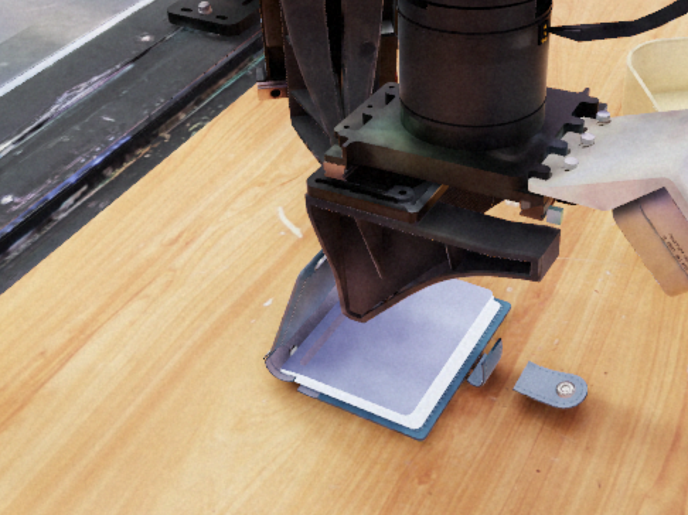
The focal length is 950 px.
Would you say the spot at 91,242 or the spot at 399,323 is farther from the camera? spot at 91,242
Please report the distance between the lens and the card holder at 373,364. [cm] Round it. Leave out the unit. 46
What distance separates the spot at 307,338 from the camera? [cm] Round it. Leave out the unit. 48
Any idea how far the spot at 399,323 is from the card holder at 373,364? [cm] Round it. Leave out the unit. 3
